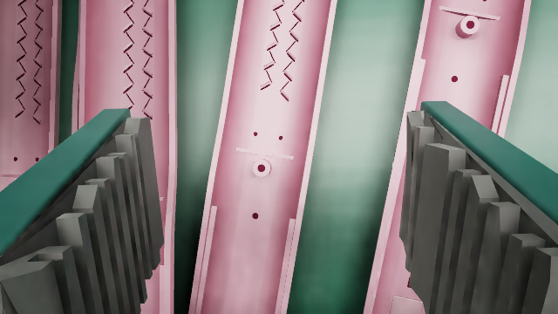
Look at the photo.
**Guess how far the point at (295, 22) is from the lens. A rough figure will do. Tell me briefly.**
Somewhere near 15 cm.

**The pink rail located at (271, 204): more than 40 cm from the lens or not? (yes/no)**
no

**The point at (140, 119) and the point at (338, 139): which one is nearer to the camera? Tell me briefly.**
Closer: the point at (140, 119)

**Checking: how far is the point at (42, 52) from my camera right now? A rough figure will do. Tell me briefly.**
It's 16 cm away.

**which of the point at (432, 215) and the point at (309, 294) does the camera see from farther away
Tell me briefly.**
That would be the point at (309, 294).

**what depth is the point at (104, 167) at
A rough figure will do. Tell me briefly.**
Close to 6 cm.

